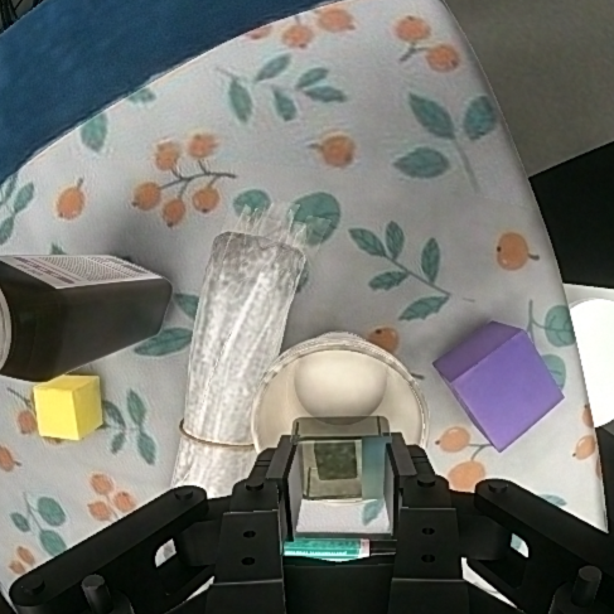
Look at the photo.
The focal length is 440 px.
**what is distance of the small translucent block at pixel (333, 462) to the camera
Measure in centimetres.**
14.4 cm

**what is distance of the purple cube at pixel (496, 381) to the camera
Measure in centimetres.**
22.3 cm

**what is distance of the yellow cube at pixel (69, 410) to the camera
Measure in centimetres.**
24.1 cm

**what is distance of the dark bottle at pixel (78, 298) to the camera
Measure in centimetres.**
15.1 cm

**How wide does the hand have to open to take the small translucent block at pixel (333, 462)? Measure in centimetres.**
2.9 cm

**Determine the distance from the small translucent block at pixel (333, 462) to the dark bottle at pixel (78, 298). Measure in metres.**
0.119 m

